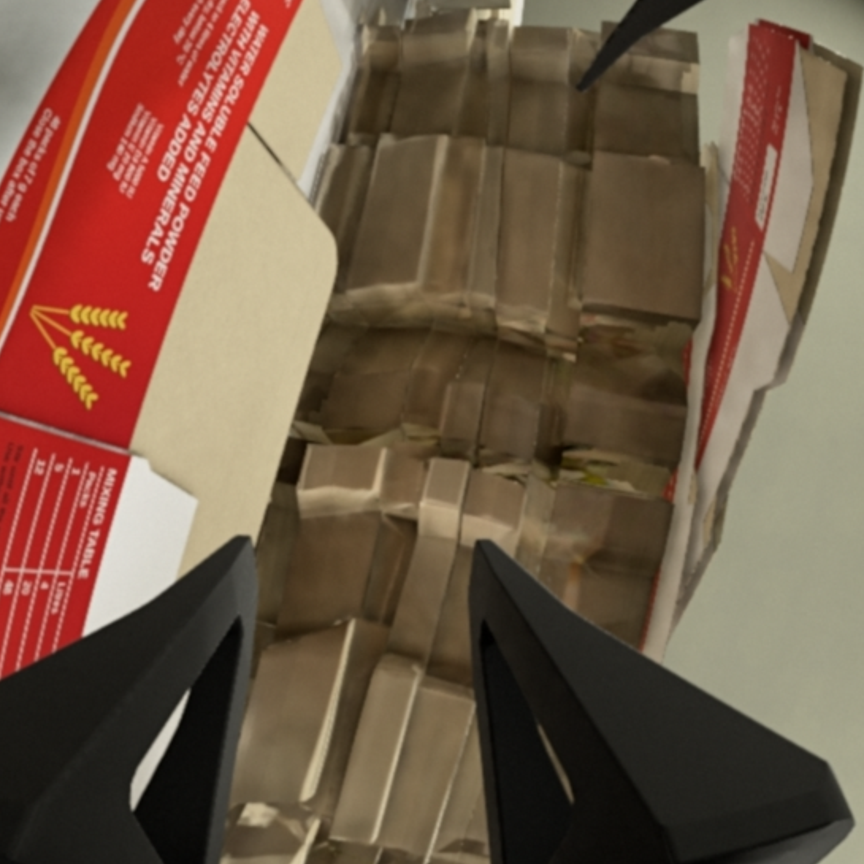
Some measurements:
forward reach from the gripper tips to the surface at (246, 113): 18 cm
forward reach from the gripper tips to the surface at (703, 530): 13 cm
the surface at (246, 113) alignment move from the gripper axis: 5 cm to the left, 7 cm up
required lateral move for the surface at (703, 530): right
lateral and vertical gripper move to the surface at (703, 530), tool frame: 16 cm to the right, 10 cm down
